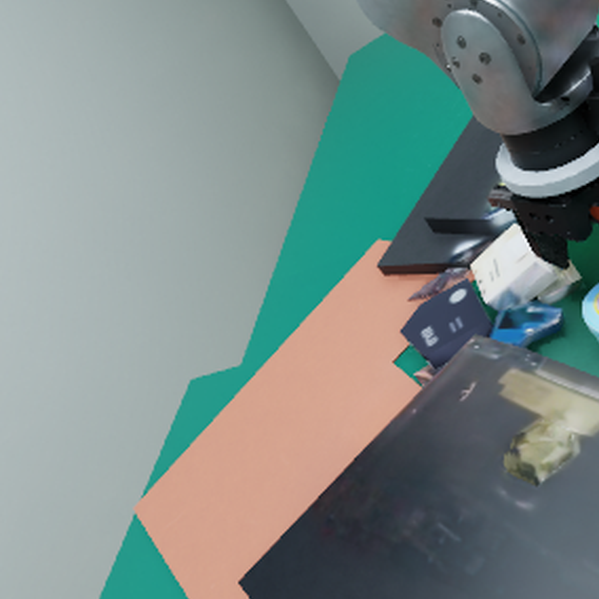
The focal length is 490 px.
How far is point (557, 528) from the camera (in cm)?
27.0
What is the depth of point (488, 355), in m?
0.365
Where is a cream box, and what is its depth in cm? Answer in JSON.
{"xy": [503, 283], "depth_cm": 40.9}
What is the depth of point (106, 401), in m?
1.284
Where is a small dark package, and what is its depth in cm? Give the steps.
Location: (433, 334)
Endpoints: (413, 346), (482, 302)
Apparent span = √((482 − 413)² + (346 − 302)²) = 82 px
Actual span ≈ 7.3 cm
Distance = focal length × actual span ÷ apparent span = 490 × 7.3 ÷ 82 = 43.6 cm
